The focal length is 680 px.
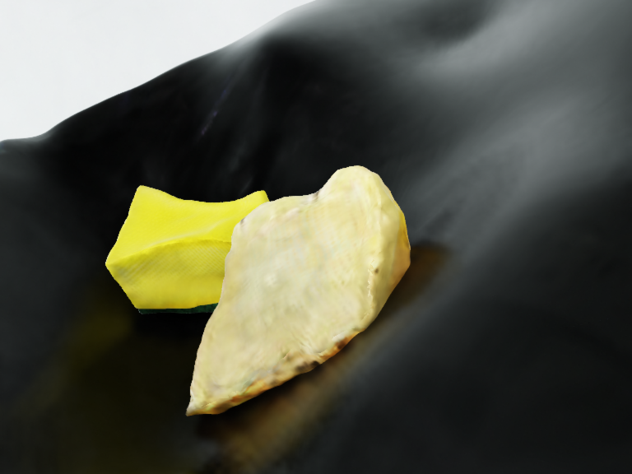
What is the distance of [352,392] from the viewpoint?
0.158 meters

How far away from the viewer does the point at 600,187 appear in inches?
5.74

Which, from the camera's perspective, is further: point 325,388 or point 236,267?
point 236,267

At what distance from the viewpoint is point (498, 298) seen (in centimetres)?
14.4

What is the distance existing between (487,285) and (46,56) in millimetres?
1062

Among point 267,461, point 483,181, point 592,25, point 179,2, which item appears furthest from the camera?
point 179,2

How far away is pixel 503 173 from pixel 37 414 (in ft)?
0.482

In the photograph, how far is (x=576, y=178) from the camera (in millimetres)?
153

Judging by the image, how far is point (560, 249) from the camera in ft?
0.462

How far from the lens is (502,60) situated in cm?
23.9

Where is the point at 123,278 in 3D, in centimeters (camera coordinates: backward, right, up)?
(-24.5, -7.0, -1.5)

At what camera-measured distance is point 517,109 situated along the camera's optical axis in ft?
0.683

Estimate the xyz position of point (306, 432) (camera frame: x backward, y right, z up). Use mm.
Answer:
(-162, -2, -47)

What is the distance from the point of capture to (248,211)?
24.3cm

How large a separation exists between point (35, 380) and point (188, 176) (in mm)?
121

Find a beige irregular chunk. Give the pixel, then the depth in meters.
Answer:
(278, 297), 0.191 meters

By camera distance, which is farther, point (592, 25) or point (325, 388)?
point (592, 25)

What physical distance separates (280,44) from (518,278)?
18.6 cm
